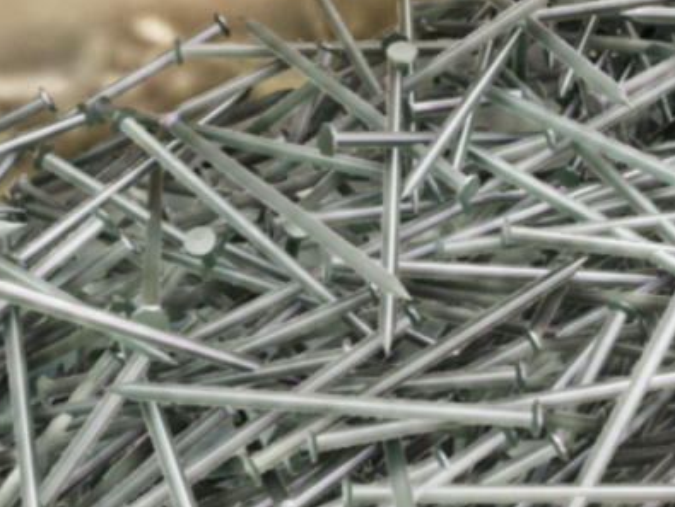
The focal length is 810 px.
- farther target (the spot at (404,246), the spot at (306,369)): spot at (404,246)
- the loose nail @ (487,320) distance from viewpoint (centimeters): 14
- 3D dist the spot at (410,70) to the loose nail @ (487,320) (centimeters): 6
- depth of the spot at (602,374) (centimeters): 15
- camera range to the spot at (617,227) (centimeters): 15
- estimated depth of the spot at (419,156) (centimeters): 16
